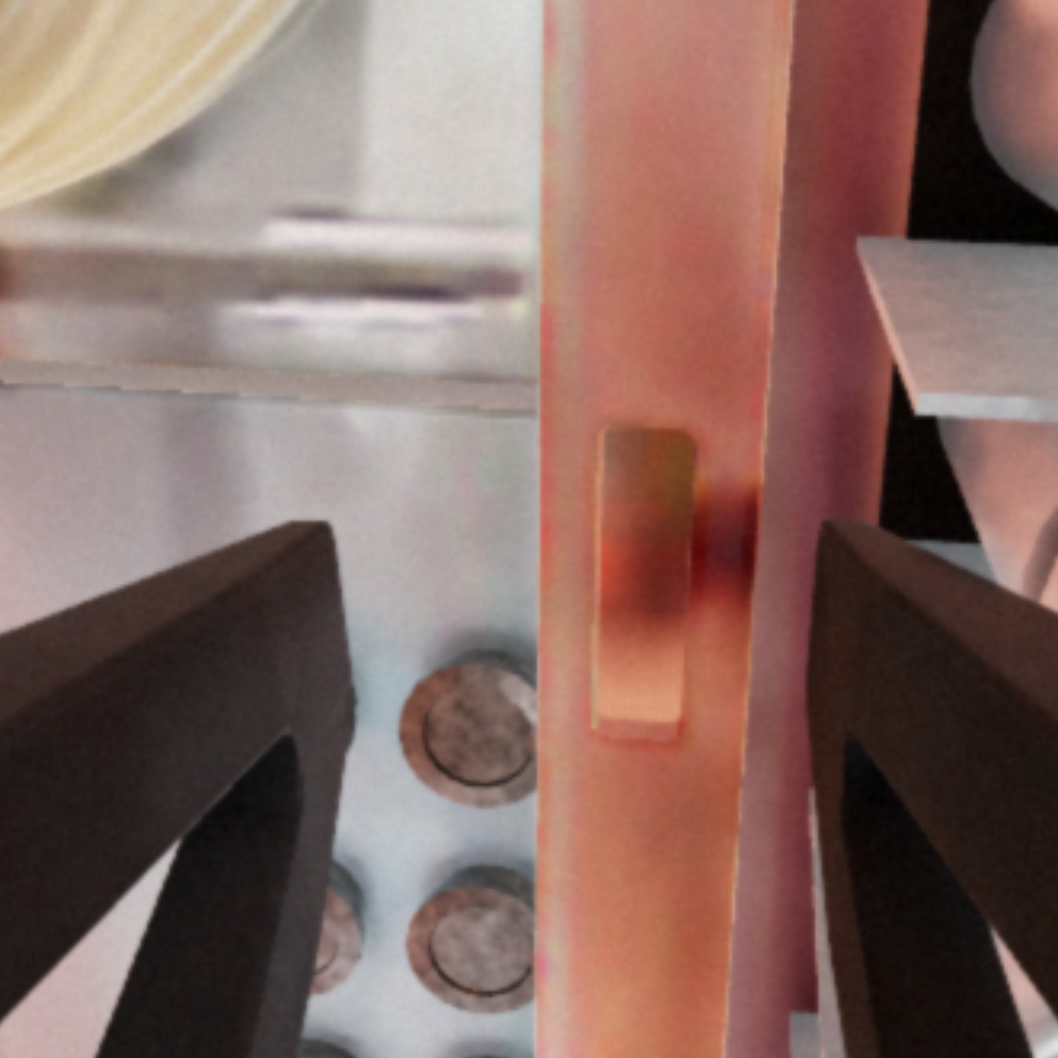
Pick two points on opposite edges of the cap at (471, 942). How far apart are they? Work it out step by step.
Physical size ≈ 2.4 cm
Endpoints: (471, 867), (471, 1013)
Apparent size = 1013 − 867 = 146 px
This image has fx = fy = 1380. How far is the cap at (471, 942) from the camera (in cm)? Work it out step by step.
Distance from the camera = focal length × physical size / apparent size = 1380 × 2.4 / 146 = 22.7 cm
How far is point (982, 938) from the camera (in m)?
0.073
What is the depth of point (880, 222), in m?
0.174
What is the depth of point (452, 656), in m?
0.207
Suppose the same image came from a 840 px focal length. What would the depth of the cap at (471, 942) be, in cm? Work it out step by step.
Distance from the camera = focal length × physical size / apparent size = 840 × 2.4 / 146 = 13.8 cm
